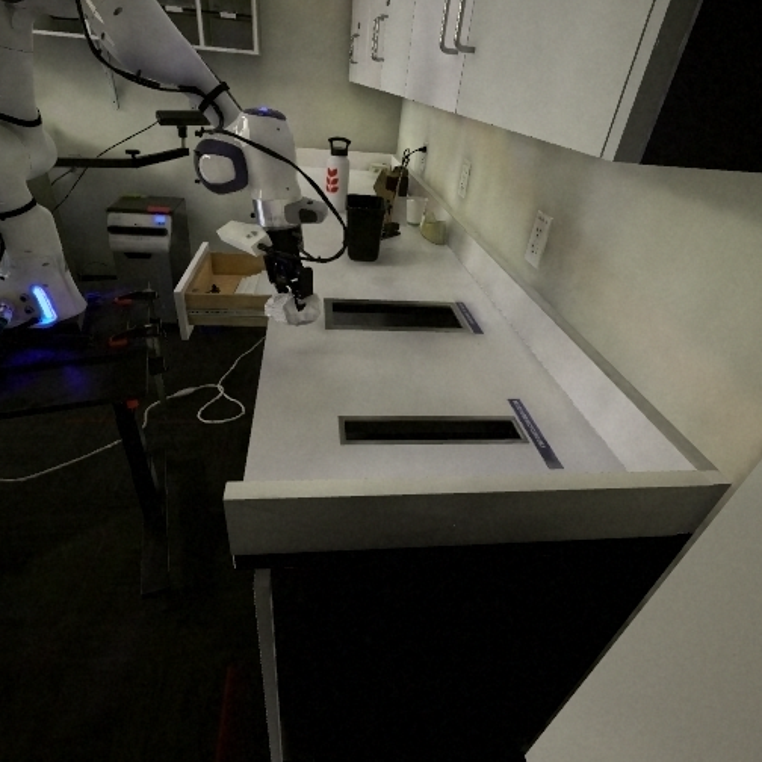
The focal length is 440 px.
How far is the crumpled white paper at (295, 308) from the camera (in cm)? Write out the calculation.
Physical size ~ 11.7 cm
Edges: (264, 306), (323, 310)
Size in pixels = sqrt((323 - 264)**2 + (310 - 306)**2) = 59 px
Depth = focal length * physical size / size in pixels = 440 * 11.7 / 59 = 87.3 cm
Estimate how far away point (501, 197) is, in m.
1.24
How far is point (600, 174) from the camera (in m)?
0.82
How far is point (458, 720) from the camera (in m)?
0.93
